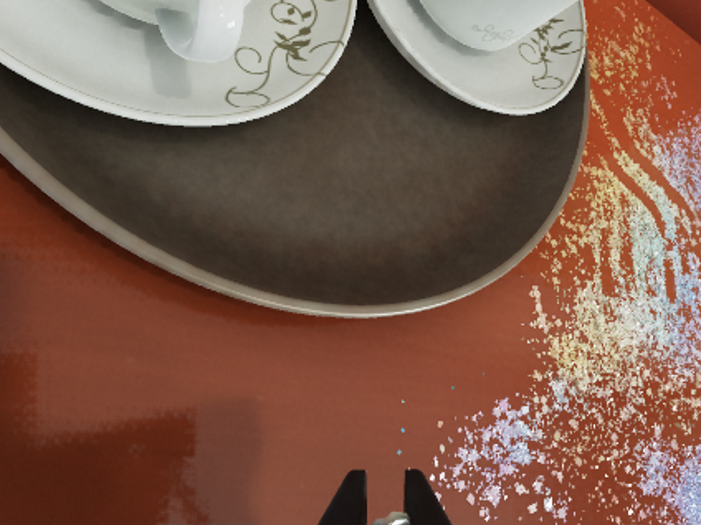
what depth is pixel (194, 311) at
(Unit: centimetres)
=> About 17.7 centimeters from the camera.
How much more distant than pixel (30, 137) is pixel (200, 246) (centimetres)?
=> by 2.2 centimeters
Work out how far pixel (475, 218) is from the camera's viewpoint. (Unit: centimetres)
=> It's roughly 23.2 centimeters from the lens.
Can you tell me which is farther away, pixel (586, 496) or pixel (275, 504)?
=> Pixel (586, 496) is further away.
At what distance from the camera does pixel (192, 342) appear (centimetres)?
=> It's roughly 17.5 centimeters from the lens.
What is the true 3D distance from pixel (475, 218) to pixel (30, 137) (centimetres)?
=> It comes to 16.1 centimeters.
